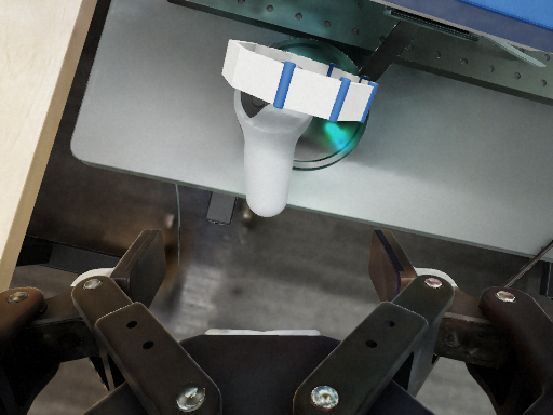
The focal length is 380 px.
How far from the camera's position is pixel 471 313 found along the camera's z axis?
111 mm

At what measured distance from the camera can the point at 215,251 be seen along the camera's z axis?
1.048 m

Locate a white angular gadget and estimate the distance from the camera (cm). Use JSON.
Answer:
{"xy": [274, 104], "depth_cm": 19.6}

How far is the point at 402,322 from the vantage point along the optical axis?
92 mm

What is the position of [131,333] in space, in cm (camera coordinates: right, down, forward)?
(-3.3, 2.9, 8.8)

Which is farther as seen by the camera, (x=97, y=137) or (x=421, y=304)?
(x=97, y=137)

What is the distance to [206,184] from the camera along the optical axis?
12.52 inches

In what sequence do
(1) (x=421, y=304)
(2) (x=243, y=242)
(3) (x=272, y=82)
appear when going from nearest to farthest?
1. (1) (x=421, y=304)
2. (3) (x=272, y=82)
3. (2) (x=243, y=242)

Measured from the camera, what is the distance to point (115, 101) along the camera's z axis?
31.7 cm

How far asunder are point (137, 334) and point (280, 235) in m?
0.985

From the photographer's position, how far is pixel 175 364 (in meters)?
0.080

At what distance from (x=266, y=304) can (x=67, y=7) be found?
853 millimetres

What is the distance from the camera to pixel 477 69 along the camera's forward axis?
1.124ft

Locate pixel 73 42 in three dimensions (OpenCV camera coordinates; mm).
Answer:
(-178, -145, 338)

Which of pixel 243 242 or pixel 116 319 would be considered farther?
pixel 243 242

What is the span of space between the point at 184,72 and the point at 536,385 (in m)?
0.316

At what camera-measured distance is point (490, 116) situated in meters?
0.351
